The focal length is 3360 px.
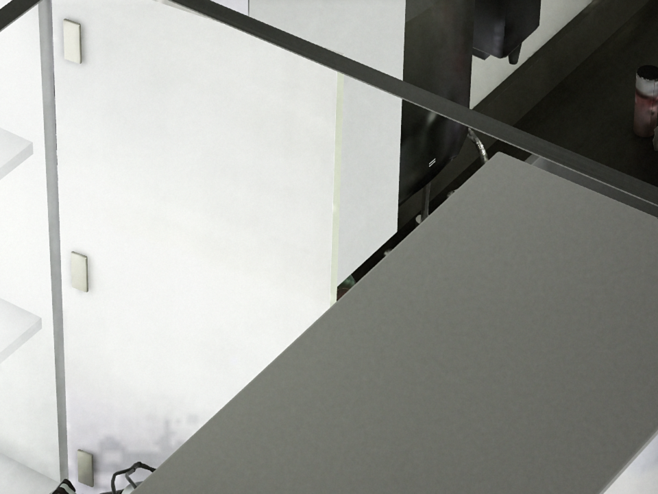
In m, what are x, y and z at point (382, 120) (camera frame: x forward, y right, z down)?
(5.021, 0.080, -0.189)

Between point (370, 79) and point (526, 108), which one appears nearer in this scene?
point (370, 79)

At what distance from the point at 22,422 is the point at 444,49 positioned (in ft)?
3.594

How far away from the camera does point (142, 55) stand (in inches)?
161.19

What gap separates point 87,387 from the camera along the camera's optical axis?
4498mm

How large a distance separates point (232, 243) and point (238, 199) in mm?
75

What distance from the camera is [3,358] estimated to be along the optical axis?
4434mm

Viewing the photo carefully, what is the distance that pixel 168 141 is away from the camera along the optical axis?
13.639 feet

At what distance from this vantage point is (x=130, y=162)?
4212 mm

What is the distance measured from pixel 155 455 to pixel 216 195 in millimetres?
493

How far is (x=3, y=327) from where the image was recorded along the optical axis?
14.633 ft

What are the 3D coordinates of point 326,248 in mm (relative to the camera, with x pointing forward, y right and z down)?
(4131, -3, 2)

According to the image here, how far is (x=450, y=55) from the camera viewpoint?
538.4 centimetres

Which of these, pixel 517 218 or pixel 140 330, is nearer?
pixel 517 218

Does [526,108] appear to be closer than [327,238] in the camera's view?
No

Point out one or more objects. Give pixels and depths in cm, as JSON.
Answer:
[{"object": "slim cylinder", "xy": [648, 97], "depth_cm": 609.7}]

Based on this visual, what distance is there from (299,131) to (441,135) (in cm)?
144.0

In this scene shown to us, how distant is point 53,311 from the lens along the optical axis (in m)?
4.457
